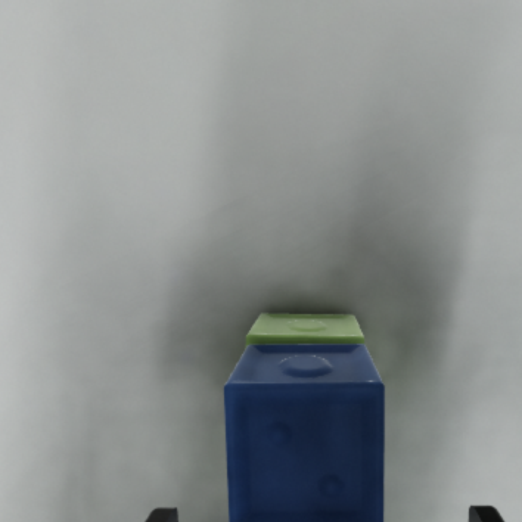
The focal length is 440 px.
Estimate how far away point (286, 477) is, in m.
0.149
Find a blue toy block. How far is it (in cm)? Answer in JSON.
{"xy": [276, 440], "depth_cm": 14.6}
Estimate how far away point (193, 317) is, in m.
0.249
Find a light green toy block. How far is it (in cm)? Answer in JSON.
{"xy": [275, 328], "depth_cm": 21.6}
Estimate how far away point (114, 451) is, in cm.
25.7
